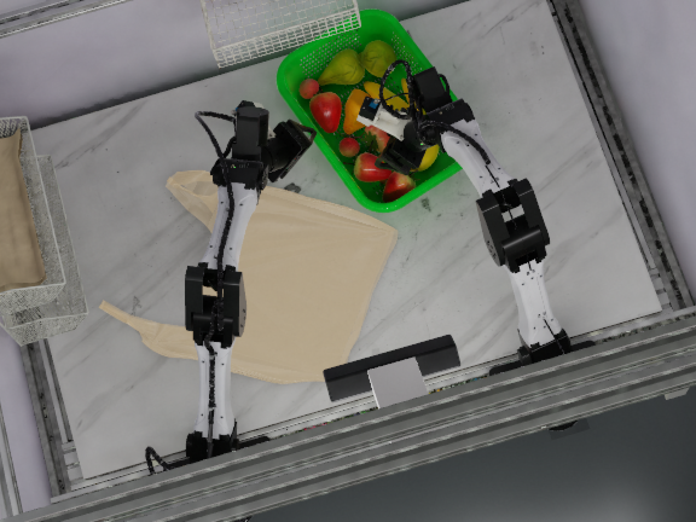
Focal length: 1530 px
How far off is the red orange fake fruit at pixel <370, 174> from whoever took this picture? 286 cm
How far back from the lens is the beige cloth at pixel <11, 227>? 260 cm
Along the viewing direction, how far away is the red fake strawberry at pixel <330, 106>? 291 cm
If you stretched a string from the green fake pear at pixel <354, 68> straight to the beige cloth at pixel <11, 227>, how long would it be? 74 cm
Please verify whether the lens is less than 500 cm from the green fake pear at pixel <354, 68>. yes
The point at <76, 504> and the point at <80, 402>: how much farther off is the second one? 125 cm
